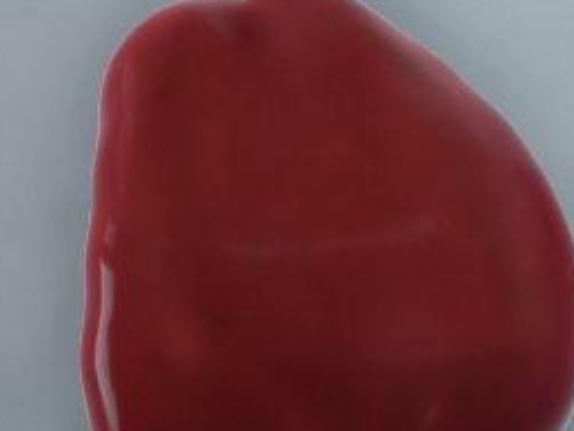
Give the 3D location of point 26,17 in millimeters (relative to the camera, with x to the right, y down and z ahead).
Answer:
(-43, -33, 216)

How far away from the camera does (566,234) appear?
160mm

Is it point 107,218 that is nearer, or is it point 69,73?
point 107,218

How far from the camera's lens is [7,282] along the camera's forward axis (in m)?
0.214

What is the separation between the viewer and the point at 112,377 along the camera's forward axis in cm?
15.5

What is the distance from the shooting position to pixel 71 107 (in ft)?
0.706

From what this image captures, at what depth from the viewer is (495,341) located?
0.149 meters

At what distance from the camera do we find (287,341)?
14.9 cm

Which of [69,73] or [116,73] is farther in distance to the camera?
[69,73]

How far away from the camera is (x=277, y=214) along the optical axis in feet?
0.508

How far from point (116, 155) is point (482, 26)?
0.251 ft

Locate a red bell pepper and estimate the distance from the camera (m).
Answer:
[271, 239], 0.153 m

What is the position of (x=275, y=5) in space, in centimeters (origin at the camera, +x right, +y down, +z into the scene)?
(-0.2, -2.8, 17.6)

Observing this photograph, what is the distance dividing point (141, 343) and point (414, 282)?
3.3 cm

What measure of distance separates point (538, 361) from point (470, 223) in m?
0.018

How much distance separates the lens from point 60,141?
215mm
